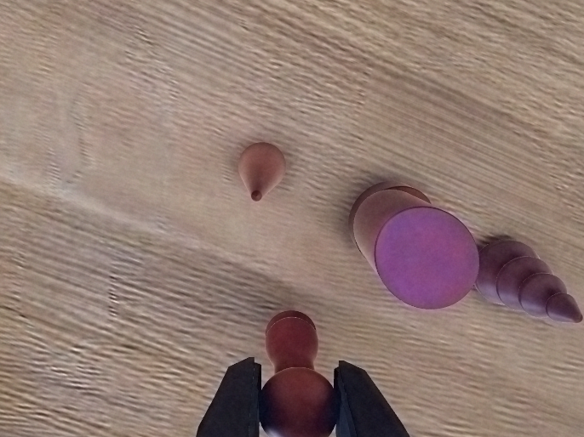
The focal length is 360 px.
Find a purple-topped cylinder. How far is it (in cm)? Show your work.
Location: (392, 237)
Opposite edges: (392, 294), (436, 206)
Size in the image = sqrt((436 - 392)^2 + (294 - 206)^2) = 98 px
True size: about 3.7 cm
Depth = focal length * true size / size in the image = 360 * 3.7 / 98 = 13.6 cm
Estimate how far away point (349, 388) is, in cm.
12.3
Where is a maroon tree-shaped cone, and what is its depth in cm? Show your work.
Location: (528, 285)
Opposite edges: (522, 311), (539, 259)
Size in the image = sqrt((539 - 522)^2 + (311 - 259)^2) = 55 px
True size: about 2.6 cm
Depth = focal length * true size / size in the image = 360 * 2.6 / 55 = 17.0 cm
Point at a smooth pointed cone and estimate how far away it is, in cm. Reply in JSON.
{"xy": [259, 178], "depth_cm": 12.4}
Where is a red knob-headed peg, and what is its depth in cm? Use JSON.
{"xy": [309, 406], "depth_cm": 12.0}
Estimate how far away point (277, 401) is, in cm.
12.2
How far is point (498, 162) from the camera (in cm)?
18.6
